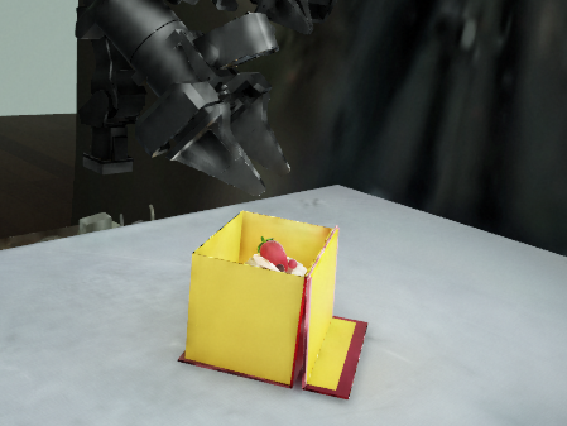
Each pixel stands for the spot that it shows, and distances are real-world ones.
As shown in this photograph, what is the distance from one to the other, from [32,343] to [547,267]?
663 mm

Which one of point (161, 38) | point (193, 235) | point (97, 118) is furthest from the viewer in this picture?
point (97, 118)

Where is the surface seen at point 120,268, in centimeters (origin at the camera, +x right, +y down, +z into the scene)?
(-18.0, 6.1, 70.1)

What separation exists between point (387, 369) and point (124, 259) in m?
0.33

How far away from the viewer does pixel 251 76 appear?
0.59m

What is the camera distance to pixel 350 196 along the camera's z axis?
3.618ft

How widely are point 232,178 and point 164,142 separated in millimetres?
67

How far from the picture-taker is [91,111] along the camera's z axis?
1.04 meters

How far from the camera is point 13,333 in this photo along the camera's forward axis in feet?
1.79

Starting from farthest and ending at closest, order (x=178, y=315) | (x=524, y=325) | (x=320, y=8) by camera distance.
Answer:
(x=320, y=8), (x=524, y=325), (x=178, y=315)

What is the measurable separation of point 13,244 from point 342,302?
81.1 cm

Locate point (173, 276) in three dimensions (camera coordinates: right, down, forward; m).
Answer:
(-0.121, 0.069, 0.699)

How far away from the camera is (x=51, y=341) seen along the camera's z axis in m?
0.54

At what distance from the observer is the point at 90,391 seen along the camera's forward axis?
48.0 centimetres

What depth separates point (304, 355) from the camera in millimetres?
504

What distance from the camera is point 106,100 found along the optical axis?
3.332 feet

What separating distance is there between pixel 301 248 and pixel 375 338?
112 mm

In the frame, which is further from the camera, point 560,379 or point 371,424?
point 560,379

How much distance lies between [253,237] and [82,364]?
0.670 ft

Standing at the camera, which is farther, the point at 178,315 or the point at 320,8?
the point at 320,8

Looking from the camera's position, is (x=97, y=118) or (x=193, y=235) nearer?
(x=193, y=235)

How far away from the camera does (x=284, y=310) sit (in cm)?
49.9

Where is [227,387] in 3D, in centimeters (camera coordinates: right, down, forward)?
(-4.4, 13.9, 50.7)
